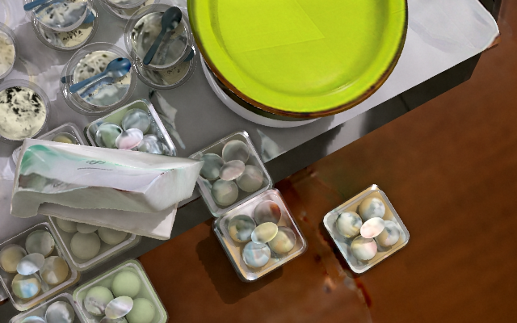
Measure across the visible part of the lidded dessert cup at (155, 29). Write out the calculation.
Physical span ≈ 8.1 cm
Opposite edges: (149, 4), (166, 69)
Apparent span = √((166 − 149)² + (69 − 4)²) = 67 px
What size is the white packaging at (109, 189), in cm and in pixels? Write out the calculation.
Physical span ≈ 17.9 cm
Opposite edges: (14, 175), (183, 200)
Apparent span = √((183 − 14)² + (200 − 175)²) = 171 px
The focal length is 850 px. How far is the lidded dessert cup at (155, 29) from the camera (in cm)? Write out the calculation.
Distance = focal length × physical span ÷ apparent span = 850 × 8.1 ÷ 67 = 102.8 cm
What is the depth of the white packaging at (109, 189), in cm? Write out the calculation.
Distance = focal length × physical span ÷ apparent span = 850 × 17.9 ÷ 171 = 89.0 cm
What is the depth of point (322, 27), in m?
0.929
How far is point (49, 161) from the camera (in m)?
0.899
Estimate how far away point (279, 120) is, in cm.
103.1
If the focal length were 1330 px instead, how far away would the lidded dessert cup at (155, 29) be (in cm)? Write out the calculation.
Distance = focal length × physical span ÷ apparent span = 1330 × 8.1 ÷ 67 = 160.8 cm
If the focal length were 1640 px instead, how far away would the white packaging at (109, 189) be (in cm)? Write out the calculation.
Distance = focal length × physical span ÷ apparent span = 1640 × 17.9 ÷ 171 = 171.7 cm
